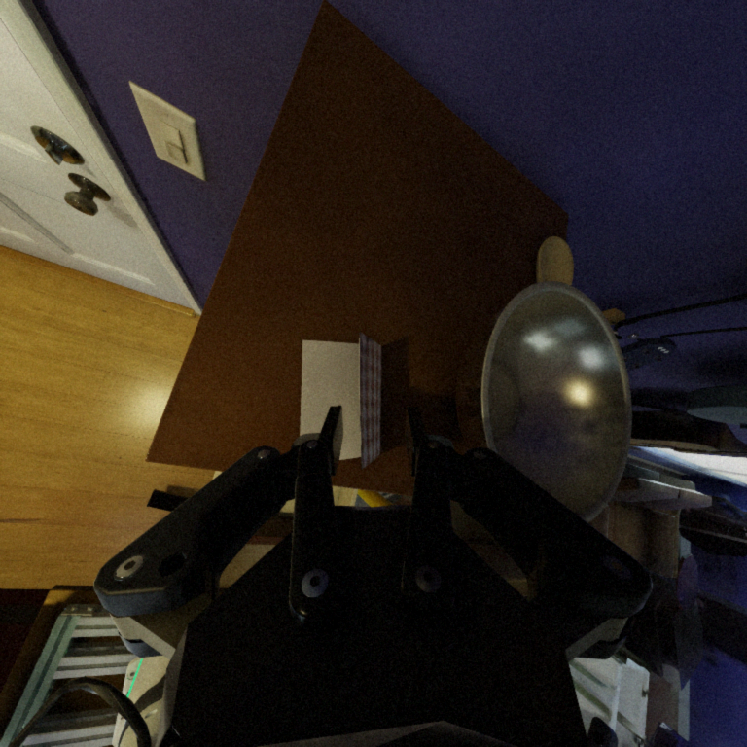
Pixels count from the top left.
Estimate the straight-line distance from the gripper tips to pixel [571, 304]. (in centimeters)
22.0 centimetres
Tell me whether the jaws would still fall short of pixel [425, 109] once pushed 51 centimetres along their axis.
no
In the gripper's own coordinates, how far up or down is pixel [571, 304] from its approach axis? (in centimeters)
up by 5.5 centimetres
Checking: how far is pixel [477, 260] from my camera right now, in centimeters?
29.1 centimetres
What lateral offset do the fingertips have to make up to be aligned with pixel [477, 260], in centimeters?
right by 11.4 centimetres
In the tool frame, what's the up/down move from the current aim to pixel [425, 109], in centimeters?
up by 24.2 centimetres
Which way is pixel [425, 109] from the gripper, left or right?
right
